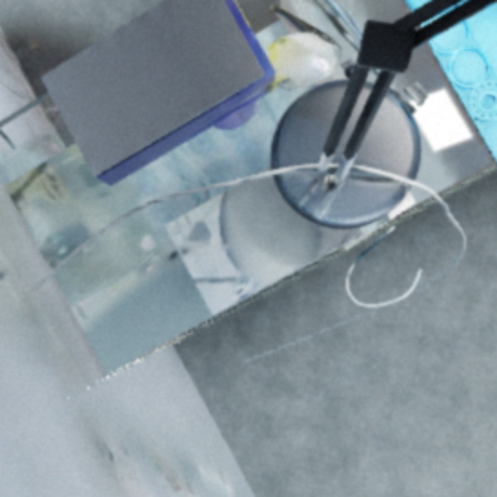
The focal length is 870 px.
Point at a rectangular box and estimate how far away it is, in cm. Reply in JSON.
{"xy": [186, 42], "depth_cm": 81.7}
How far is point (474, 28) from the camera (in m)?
0.867
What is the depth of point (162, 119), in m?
0.825
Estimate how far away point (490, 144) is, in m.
0.868
